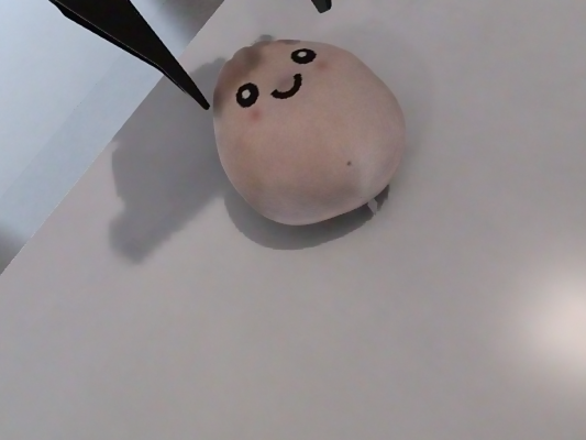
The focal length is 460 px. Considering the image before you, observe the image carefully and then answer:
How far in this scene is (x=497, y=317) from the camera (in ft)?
0.694

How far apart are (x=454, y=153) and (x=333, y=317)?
0.106m

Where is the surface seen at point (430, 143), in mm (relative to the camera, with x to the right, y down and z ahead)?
(74, -41, 251)

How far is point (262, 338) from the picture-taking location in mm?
237

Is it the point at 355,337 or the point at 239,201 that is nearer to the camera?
the point at 355,337

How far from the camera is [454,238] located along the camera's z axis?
0.229 meters

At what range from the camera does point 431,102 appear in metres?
0.260

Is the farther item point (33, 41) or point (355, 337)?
point (33, 41)

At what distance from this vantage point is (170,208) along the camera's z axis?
281 millimetres

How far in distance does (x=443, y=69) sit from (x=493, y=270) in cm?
11.8

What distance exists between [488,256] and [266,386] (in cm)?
12.4

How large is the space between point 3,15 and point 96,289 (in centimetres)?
189.5

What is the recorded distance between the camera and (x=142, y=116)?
31.5cm

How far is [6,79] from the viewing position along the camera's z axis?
5.127ft

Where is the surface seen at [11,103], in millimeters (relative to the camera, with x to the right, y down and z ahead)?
(-924, -380, 1509)

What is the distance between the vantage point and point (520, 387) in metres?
0.199

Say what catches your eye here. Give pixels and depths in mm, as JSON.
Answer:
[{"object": "pink dumpling toy", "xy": [295, 111], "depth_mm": 197}]
